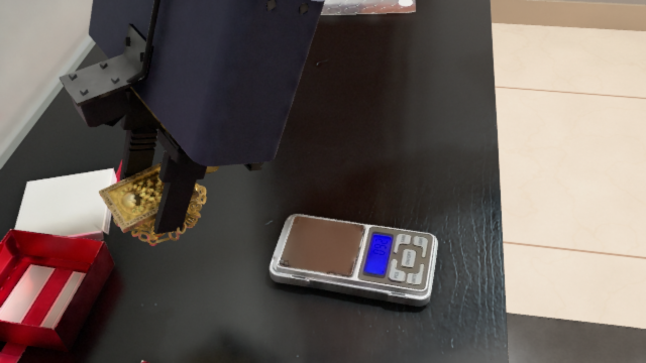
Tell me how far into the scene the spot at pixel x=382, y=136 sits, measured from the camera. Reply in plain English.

Along the camera's viewing axis, the spot at pixel x=382, y=136 is 0.584 metres out.

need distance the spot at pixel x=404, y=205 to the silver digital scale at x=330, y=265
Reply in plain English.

The Euclidean distance from the spot at pixel x=404, y=205 to the silver digital scale at x=330, y=265 measures 0.098 metres.

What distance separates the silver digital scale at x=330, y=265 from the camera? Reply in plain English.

The range from the camera to the silver digital scale at x=330, y=265 is 0.457 metres.

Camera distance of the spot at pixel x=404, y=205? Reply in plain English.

The camera is separated from the spot at pixel x=404, y=205 by 0.521 metres.

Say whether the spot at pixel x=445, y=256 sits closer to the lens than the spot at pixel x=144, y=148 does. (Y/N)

N

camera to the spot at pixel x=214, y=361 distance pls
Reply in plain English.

From the look of it, the spot at pixel x=214, y=361 is 0.424 metres from the camera.

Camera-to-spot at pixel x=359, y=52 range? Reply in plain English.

From the look of it, the spot at pixel x=359, y=52 is 0.684 metres from the camera.

